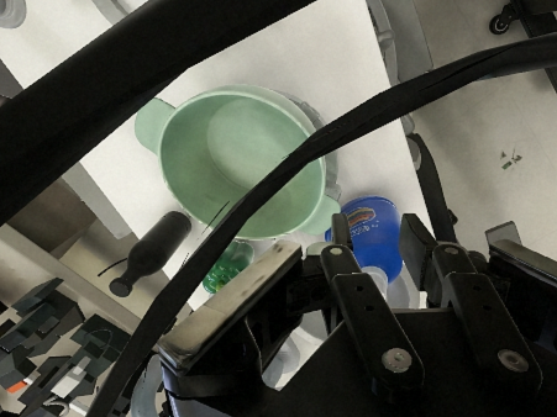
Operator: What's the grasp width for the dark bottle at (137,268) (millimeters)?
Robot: 30 millimeters
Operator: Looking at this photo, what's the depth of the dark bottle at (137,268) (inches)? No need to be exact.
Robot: 11 inches
